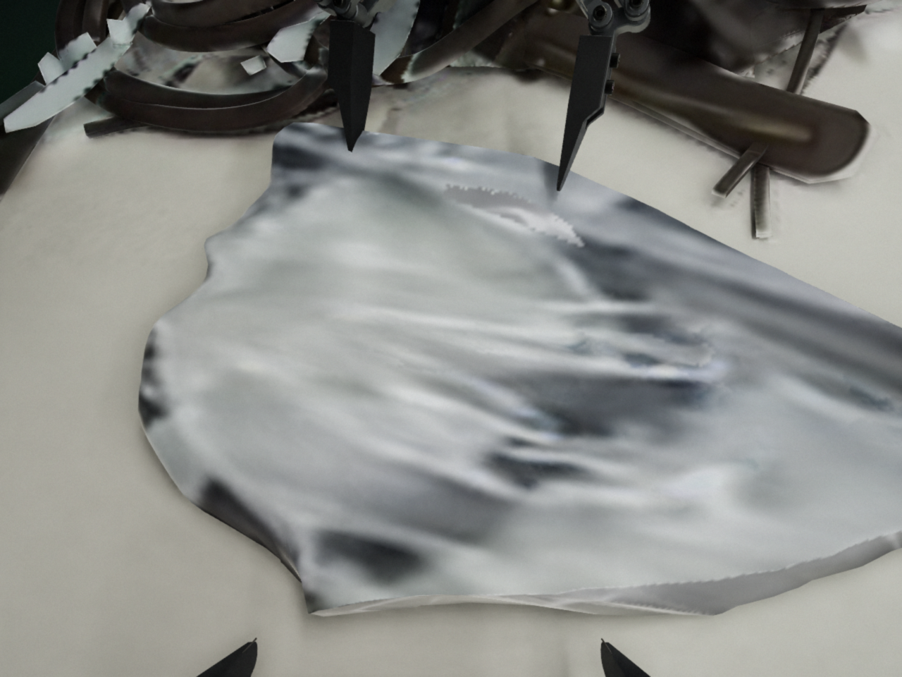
Prompt: Tell the distance of the fingers tips to the spot at (435, 368).
Response: around 93 millimeters

Prompt: From the fingertips, how would one move along the gripper's axes to arrive at the spot at (487, 233)?
Response: right: 24 millimeters / up: 137 millimeters / forward: 87 millimeters

Prompt: how far r the fingers from the spot at (275, 48)
Response: around 286 millimeters

